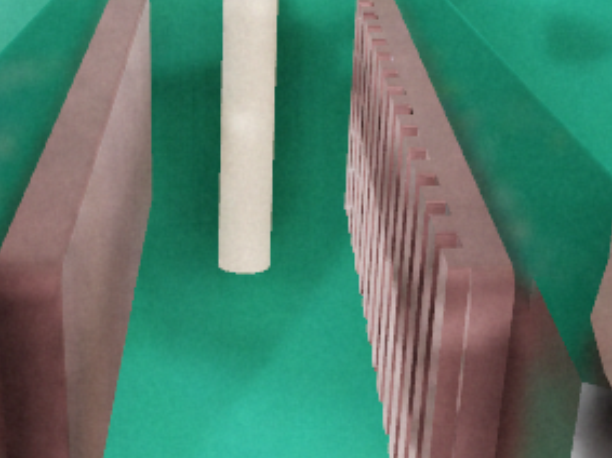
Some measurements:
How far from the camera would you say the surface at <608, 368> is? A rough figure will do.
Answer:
About 5cm.
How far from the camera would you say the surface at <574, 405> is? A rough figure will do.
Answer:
About 5cm.
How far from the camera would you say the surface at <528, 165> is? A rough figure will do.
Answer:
About 7cm.
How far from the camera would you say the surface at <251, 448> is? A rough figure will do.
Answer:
About 14cm.
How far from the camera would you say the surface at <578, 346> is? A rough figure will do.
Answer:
About 5cm.
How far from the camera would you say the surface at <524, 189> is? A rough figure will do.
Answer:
About 7cm.
